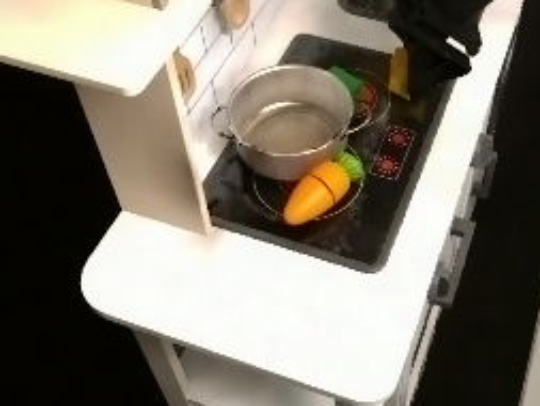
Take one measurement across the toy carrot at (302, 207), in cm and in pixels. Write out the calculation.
True size ≈ 4.8 cm
Opposite edges: (286, 224), (324, 186)
Apparent size = √((324 − 286)² + (224 − 186)²) = 54 px
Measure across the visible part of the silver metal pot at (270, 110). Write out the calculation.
True size ≈ 12.5 cm
Opposite edges: (245, 164), (334, 75)
Apparent size = √((334 − 245)² + (164 − 75)²) = 126 px
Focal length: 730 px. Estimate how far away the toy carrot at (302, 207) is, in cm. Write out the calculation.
Depth = focal length × true size / apparent size = 730 × 4.8 / 54 = 64.9 cm
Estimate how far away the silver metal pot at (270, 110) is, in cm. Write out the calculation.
Depth = focal length × true size / apparent size = 730 × 12.5 / 126 = 72.4 cm
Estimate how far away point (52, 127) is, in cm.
150.0
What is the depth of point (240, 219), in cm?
68.3
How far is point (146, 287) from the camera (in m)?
0.639
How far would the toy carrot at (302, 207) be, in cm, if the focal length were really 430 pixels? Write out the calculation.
Depth = focal length × true size / apparent size = 430 × 4.8 / 54 = 38.2 cm
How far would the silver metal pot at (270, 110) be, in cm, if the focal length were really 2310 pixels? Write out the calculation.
Depth = focal length × true size / apparent size = 2310 × 12.5 / 126 = 229.2 cm
